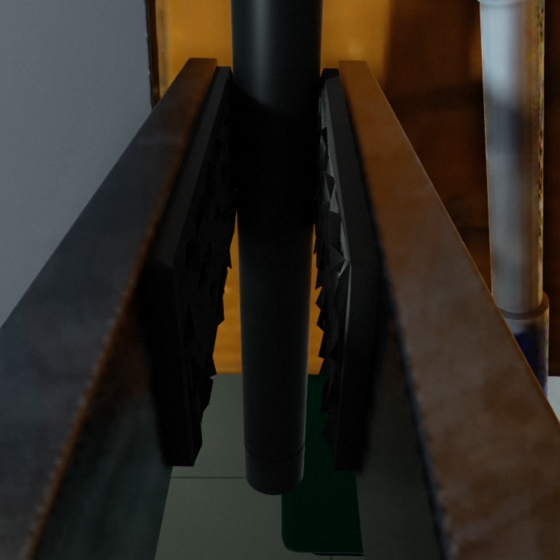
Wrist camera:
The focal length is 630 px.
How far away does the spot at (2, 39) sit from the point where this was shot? 11.0 centimeters
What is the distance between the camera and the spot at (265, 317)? 9.8 centimeters
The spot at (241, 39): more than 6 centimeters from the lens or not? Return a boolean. true
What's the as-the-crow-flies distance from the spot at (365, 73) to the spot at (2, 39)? 6.7 centimeters
